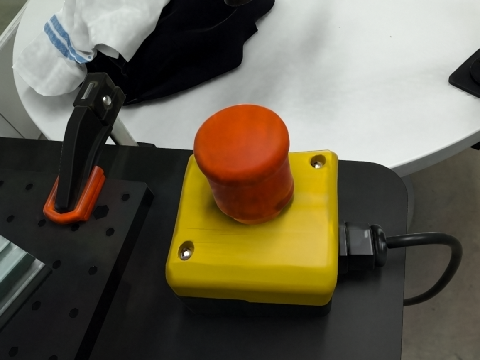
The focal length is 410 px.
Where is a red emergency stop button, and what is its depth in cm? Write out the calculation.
Position in the image: (255, 134)
Edge pixels: (237, 104), (249, 220)
Apparent span = √((249 - 237)² + (220 - 104)²) = 117 px
Actual span ≈ 4.8 cm
Depth = focal length · actual span / apparent span = 410 · 4.8 / 117 = 16.8 cm
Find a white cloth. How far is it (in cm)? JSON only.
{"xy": [113, 27], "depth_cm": 46.6}
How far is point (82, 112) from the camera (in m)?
0.268
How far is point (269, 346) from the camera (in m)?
0.213
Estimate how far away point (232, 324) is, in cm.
22.3
